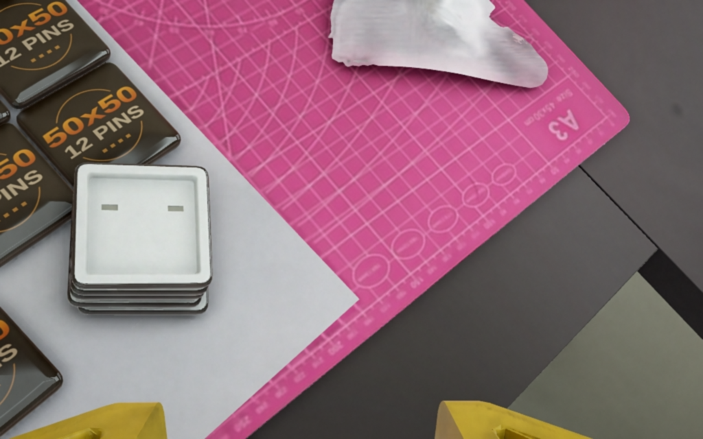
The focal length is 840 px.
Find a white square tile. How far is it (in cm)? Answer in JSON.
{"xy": [158, 209], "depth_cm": 32.4}
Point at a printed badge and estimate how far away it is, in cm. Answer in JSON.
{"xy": [99, 132], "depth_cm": 35.5}
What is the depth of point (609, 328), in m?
1.274
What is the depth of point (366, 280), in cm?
36.8
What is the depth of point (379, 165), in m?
0.395
